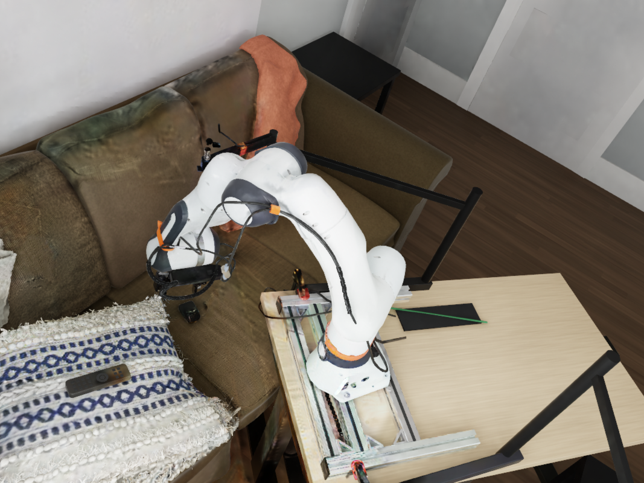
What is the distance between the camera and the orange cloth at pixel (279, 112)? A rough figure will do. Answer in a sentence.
The orange cloth at pixel (279, 112) lies at roughly 226 cm from the camera.
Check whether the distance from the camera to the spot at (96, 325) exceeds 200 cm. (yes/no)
No.
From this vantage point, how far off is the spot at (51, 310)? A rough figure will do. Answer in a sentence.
From the look of it, the spot at (51, 310) is 168 cm from the camera.
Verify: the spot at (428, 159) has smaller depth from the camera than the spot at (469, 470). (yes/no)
No.
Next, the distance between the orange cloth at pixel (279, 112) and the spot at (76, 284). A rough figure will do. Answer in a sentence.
From the orange cloth at pixel (279, 112) to the spot at (76, 284) it is 100 cm.
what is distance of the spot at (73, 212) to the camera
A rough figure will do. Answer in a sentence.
Along the camera's viewing axis, the spot at (73, 212) is 167 cm out.
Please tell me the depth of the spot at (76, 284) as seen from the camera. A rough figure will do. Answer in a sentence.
In camera coordinates, the spot at (76, 284) has a depth of 172 cm.
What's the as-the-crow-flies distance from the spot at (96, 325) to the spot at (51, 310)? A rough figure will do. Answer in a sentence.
The Euclidean distance from the spot at (96, 325) to the spot at (51, 310) measures 30 cm.
